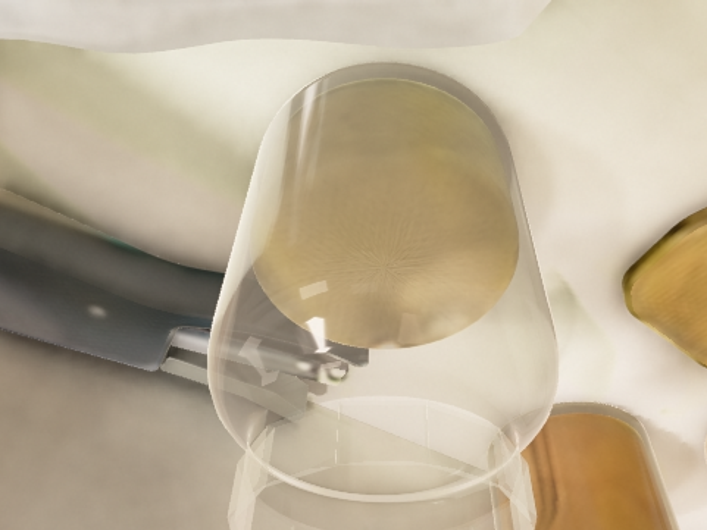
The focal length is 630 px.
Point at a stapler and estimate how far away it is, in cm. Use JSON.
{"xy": [84, 279], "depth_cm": 20.8}
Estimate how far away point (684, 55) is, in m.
0.178
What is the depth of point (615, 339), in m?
0.265
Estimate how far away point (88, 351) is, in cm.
23.4
